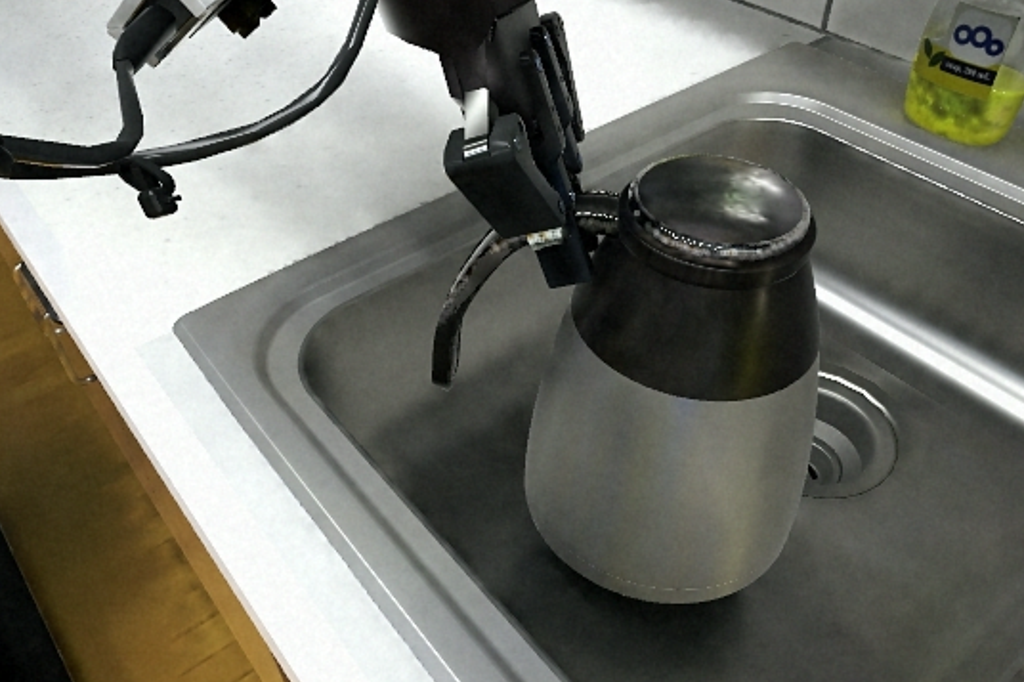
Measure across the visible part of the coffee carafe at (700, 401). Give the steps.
Physical span ≈ 13.0 cm
Edges: (542, 375), (815, 421)
Span in pixels = √((815 − 542)² + (421 − 375)²) = 277 px
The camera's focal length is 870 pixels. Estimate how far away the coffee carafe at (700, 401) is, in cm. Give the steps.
Depth = focal length × physical span ÷ span in pixels = 870 × 13.0 ÷ 277 = 40.8 cm
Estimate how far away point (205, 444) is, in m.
0.421
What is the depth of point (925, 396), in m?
0.602
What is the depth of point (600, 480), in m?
0.409
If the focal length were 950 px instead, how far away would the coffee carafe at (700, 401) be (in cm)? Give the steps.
Depth = focal length × physical span ÷ span in pixels = 950 × 13.0 ÷ 277 = 44.6 cm
